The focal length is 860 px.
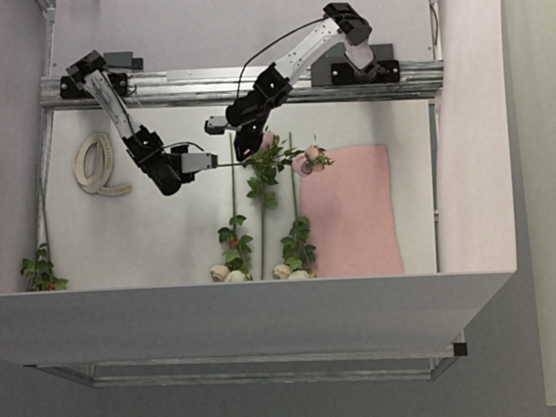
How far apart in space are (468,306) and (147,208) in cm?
108.2

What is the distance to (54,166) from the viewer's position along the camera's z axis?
8.240ft

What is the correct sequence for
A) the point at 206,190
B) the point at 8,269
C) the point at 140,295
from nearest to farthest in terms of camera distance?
1. the point at 140,295
2. the point at 8,269
3. the point at 206,190

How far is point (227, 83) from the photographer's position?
255.2 centimetres

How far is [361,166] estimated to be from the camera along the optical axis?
2447 millimetres

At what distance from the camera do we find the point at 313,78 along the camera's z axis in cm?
251.8

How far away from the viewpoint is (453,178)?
83.75 inches

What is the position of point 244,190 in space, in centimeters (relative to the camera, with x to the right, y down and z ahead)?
(-9.5, -5.2, 245.3)

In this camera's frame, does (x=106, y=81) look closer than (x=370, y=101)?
Yes

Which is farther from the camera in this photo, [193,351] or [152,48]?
[152,48]

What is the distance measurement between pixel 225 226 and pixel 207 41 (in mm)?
578

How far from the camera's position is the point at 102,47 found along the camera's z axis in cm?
260.3

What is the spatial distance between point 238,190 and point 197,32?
515mm

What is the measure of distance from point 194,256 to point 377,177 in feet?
1.84

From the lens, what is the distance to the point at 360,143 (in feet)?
8.11

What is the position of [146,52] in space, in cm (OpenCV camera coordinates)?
(-39.4, -47.0, 258.9)

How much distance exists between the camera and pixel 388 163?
2449 mm
